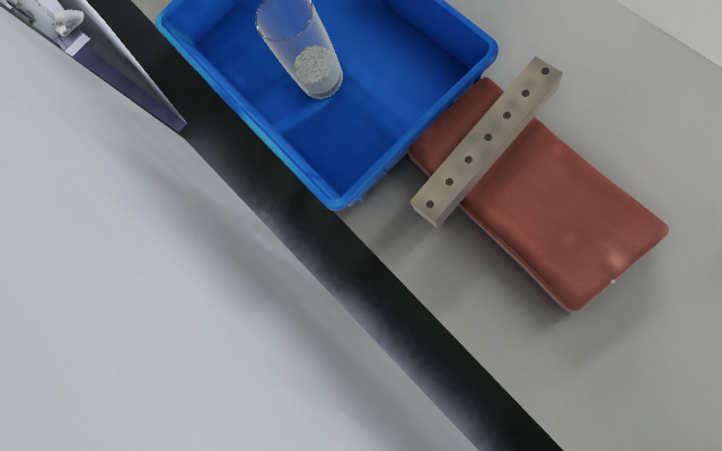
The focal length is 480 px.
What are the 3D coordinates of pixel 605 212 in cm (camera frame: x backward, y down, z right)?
(-45.2, -1.2, 22.8)

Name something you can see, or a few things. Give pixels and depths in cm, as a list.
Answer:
- tan block [496,136]: 46.3 cm
- red brown block [529,221]: 47.1 cm
- clear tall glass [300,53]: 49.8 cm

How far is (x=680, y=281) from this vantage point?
0.465 metres

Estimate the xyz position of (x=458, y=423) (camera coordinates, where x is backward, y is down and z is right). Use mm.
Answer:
(-1194, 487, 240)

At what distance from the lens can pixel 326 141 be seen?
58.3 centimetres

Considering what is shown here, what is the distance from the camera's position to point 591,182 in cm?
46.6

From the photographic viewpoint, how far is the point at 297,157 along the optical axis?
1.855 feet

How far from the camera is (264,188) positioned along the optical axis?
1.471 metres

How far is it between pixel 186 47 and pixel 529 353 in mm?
539

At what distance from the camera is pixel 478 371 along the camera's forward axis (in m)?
1.211

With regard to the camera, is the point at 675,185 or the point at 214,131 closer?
the point at 675,185

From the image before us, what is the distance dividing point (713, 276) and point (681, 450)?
0.162 metres

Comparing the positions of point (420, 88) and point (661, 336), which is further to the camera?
point (420, 88)

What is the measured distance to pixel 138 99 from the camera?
4.579 ft

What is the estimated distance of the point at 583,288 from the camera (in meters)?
0.439

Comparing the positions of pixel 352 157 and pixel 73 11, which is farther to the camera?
pixel 73 11

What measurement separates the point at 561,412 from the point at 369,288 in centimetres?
88.0

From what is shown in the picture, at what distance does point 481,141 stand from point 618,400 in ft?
0.903
